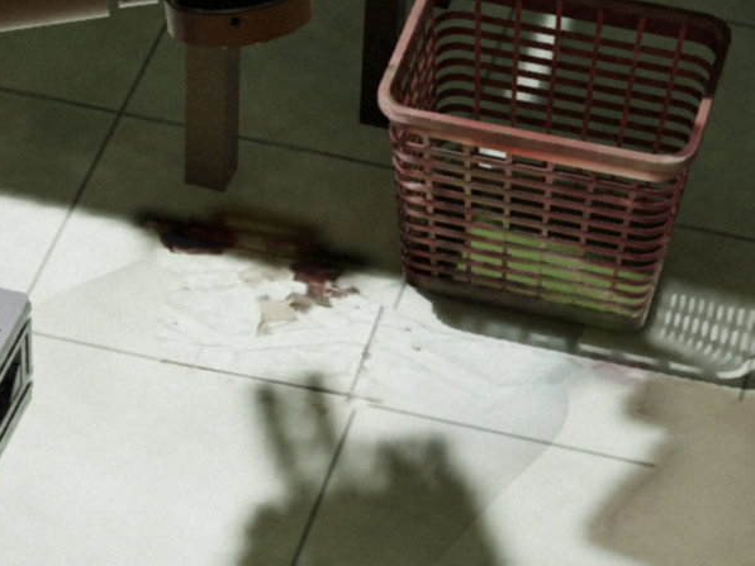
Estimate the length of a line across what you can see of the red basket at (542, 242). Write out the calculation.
Physical size ≈ 33.1 cm
Opposite edges: (385, 114), (687, 176)
Apparent size = √((687 - 385)² + (176 - 114)²) = 308 px
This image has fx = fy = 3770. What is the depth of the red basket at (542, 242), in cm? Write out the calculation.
Distance = focal length · physical size / apparent size = 3770 · 33.1 / 308 = 405.2 cm
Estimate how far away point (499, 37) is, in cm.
428.7
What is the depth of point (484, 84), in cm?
432.7
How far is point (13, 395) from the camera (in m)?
3.669
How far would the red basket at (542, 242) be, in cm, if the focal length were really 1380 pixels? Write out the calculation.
Distance = focal length · physical size / apparent size = 1380 · 33.1 / 308 = 148.3 cm
